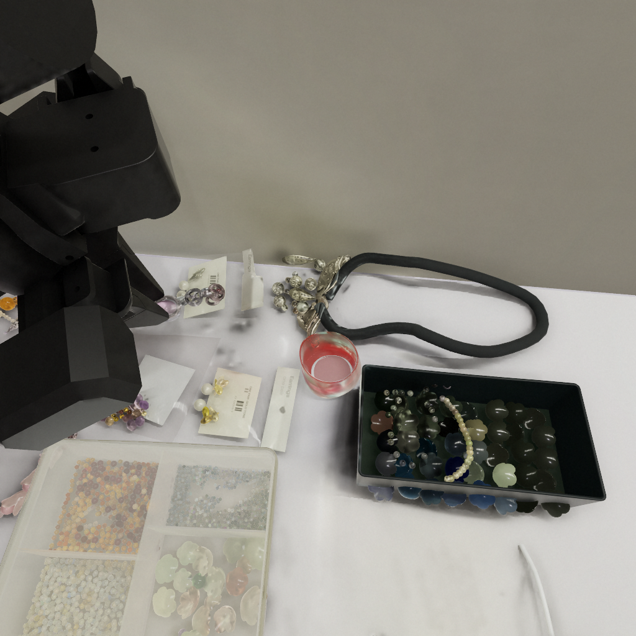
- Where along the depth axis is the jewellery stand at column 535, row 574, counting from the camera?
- about 250 millimetres
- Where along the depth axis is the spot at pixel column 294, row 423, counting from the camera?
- about 306 millimetres
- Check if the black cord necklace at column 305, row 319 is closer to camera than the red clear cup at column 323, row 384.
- no
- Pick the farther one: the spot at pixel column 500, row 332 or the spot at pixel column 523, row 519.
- the spot at pixel column 500, row 332
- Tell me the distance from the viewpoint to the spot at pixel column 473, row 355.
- about 311 millimetres
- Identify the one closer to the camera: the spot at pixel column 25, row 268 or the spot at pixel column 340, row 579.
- the spot at pixel column 25, row 268
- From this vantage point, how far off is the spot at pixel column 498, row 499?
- about 268 millimetres
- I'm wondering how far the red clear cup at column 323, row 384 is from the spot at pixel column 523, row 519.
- about 150 millimetres
